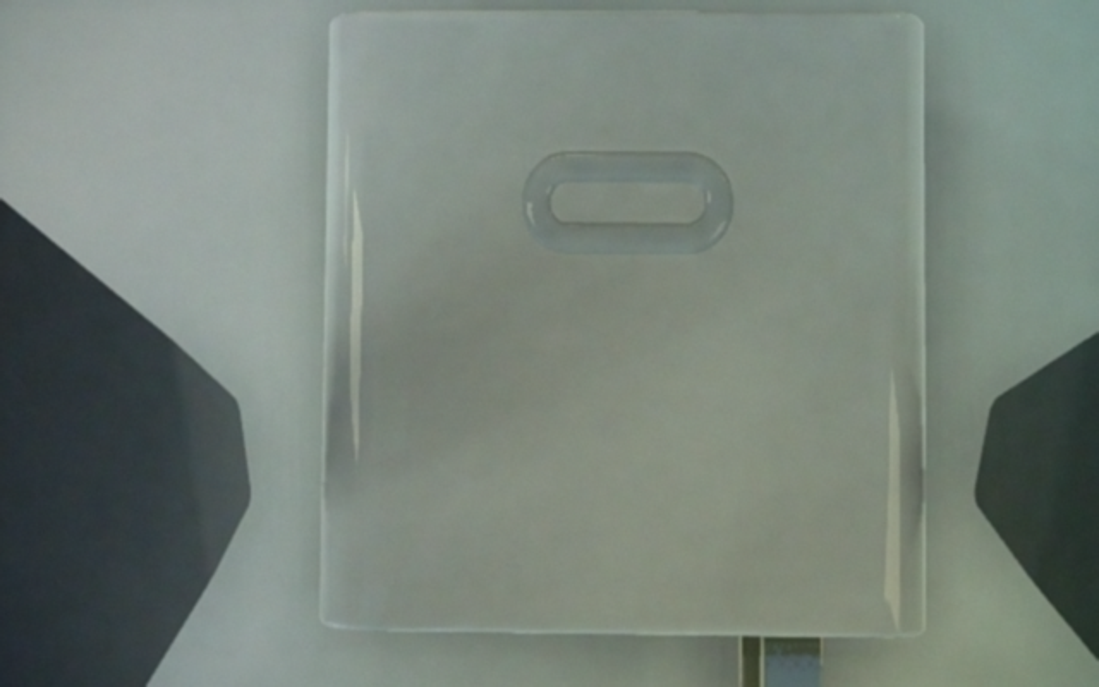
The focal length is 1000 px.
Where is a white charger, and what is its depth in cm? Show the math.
Pixel: (536, 440)
Edges: (622, 633), (627, 10)
Size in the image = √((627 − 622)² + (633 − 10)²) = 623 px
True size ≈ 5.9 cm
Depth = focal length × true size / size in the image = 1000 × 5.9 / 623 = 9.5 cm
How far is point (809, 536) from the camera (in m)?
0.094
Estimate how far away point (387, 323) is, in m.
0.096
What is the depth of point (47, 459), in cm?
6.3
